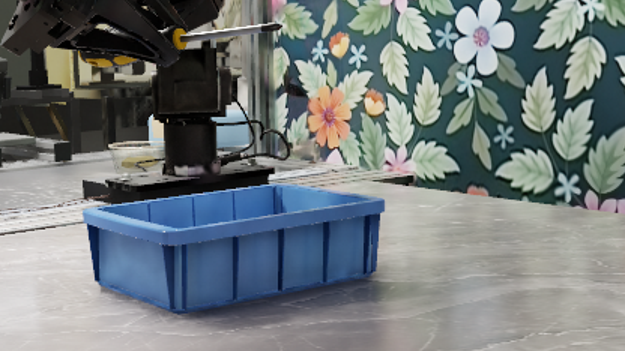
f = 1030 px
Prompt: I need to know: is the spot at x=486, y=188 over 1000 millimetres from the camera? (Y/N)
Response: Y

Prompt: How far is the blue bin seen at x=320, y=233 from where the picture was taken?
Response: 766 millimetres

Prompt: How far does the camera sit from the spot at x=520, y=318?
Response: 685 millimetres

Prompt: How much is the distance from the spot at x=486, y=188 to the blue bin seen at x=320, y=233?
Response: 576 millimetres

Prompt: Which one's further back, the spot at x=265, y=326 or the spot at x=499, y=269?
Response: The spot at x=499, y=269

